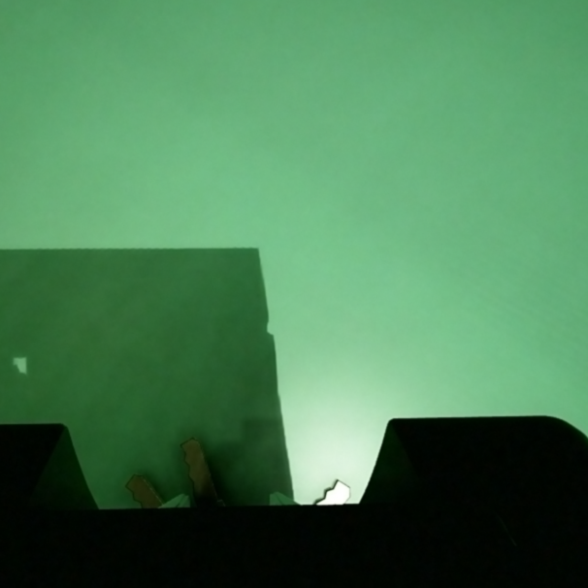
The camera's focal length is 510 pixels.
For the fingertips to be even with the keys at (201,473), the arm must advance 1 cm.
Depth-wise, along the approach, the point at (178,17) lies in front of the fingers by 11 cm.
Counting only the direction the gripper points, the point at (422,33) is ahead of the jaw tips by 11 cm.
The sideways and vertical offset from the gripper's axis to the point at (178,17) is 2 cm to the left and 13 cm up.
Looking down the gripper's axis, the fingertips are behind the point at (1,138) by 8 cm.
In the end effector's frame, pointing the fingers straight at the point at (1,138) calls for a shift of 8 cm to the left and 9 cm up.
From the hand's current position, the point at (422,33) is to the right.
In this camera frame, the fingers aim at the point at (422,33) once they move up.
